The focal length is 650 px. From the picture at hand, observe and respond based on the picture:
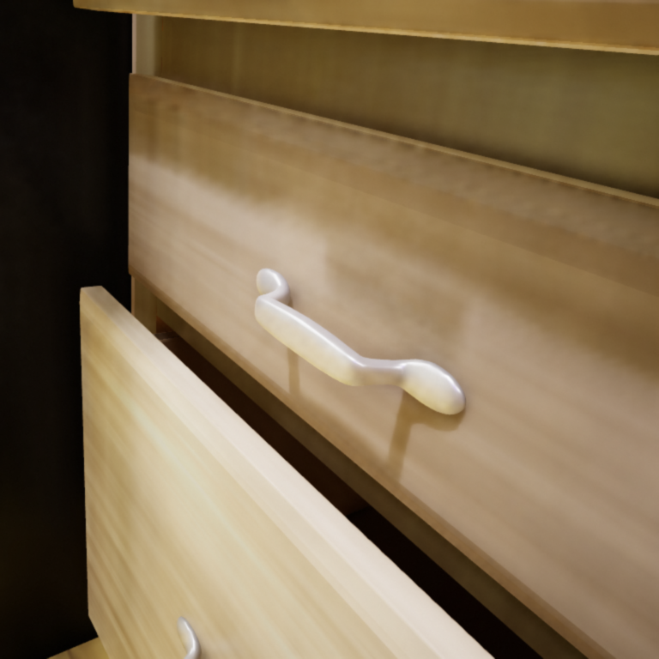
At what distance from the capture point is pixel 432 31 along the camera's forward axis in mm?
165

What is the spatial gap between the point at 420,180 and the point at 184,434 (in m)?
0.178

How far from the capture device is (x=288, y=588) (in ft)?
0.845

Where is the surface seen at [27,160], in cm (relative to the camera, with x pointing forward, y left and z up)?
(43.3, 20.2, 11.3)

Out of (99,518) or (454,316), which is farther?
(99,518)

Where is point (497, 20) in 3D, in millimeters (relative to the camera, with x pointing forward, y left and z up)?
(148, -38, 71)

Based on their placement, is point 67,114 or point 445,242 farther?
point 67,114

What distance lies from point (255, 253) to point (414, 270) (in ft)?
0.348

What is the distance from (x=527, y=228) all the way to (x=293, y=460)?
1.396 feet

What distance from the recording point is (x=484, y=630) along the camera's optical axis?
1.774 ft

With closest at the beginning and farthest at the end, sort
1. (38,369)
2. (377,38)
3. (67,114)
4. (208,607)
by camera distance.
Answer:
(377,38), (208,607), (67,114), (38,369)

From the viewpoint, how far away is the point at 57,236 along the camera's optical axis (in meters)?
0.464

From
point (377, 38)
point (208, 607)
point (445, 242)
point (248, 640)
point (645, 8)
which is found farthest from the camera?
point (208, 607)

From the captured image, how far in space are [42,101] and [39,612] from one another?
17.29 inches

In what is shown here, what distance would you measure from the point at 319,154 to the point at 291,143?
20 millimetres

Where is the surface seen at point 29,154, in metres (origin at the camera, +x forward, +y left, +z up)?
(0.433, 0.200, 0.117)

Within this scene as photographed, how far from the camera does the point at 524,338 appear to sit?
0.191m

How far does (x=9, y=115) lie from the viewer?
0.417m

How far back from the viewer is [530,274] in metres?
0.186

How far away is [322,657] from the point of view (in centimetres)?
24.4

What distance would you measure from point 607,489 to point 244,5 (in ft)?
0.647

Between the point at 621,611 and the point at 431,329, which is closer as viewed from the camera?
the point at 621,611

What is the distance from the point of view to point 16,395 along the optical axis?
49.1 centimetres
